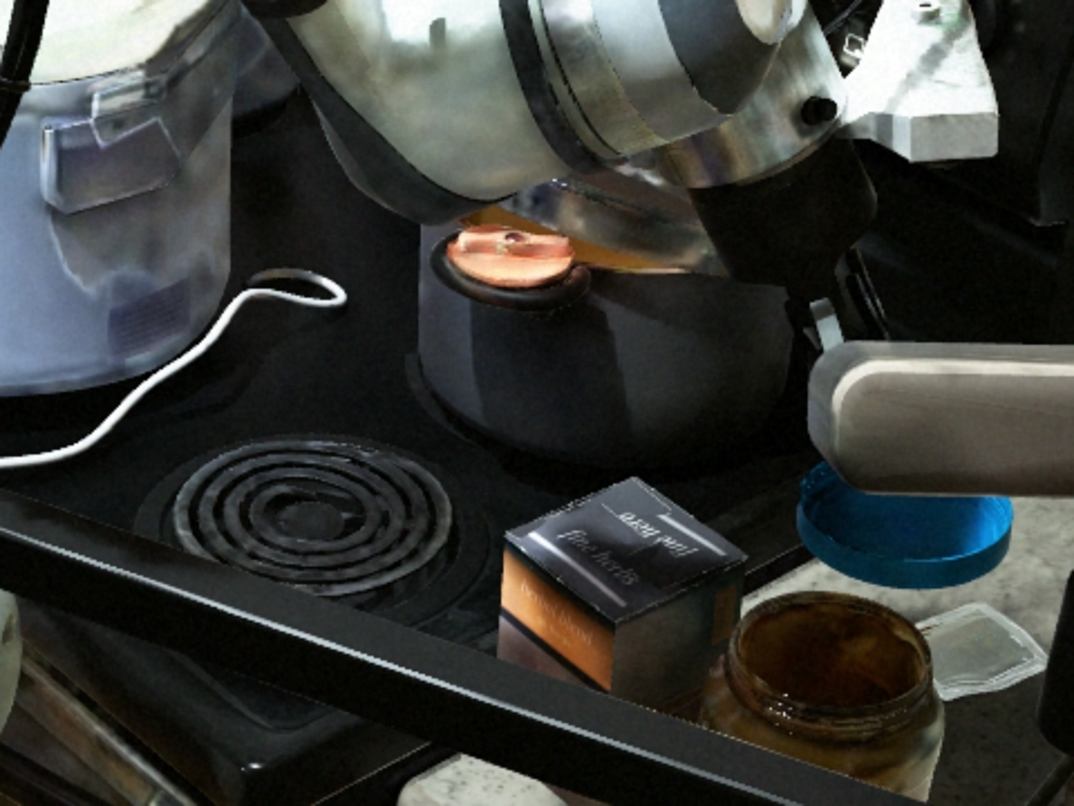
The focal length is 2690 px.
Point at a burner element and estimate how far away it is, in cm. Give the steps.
Location: (300, 538)
Opposite edges: (177, 496), (447, 539)
Apparent span = √((447 - 177)² + (539 - 496)²) = 273 px
Physical span ≈ 14.8 cm
Depth = focal length · physical span / apparent span = 2690 · 14.8 / 273 = 145.8 cm
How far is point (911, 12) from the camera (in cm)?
116.9
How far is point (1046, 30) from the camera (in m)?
1.50
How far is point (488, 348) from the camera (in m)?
1.48
